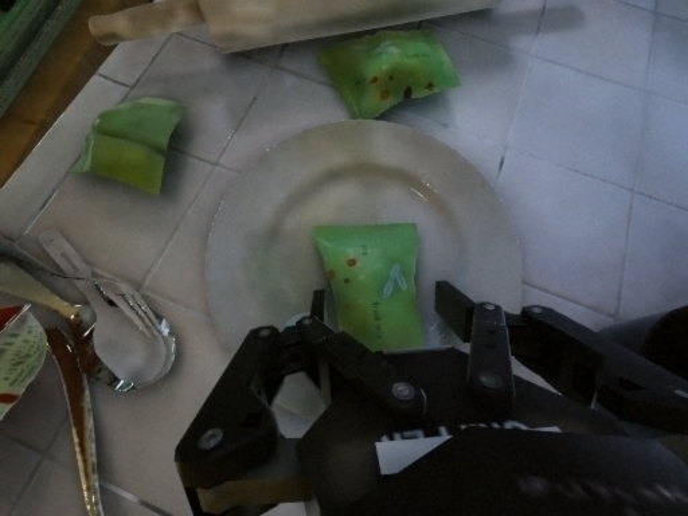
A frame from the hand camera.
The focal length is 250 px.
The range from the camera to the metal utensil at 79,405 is 15.9 centimetres.
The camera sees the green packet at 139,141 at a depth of 18.5 centimetres.
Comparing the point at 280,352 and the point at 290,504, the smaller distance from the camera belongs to the point at 280,352.
